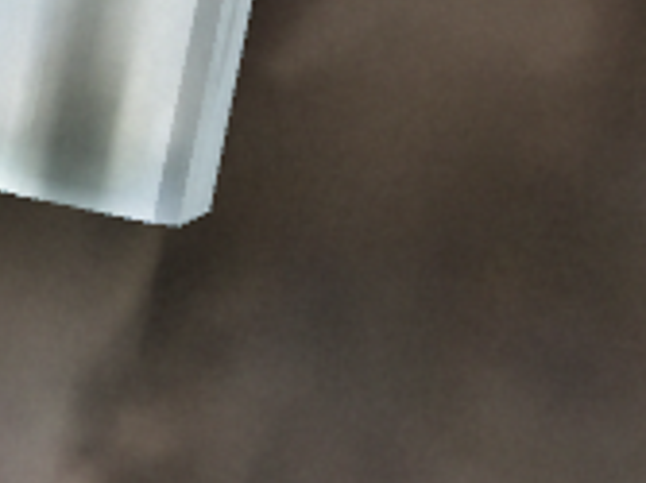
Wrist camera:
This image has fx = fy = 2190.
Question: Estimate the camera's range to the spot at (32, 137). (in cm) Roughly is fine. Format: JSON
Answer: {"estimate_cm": 8}

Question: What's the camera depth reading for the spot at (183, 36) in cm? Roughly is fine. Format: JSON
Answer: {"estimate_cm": 8}

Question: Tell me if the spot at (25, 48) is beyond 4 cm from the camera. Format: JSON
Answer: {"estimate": true}

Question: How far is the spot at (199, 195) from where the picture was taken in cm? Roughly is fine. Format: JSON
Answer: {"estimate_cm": 8}

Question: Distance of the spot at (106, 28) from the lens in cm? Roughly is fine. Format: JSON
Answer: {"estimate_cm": 8}

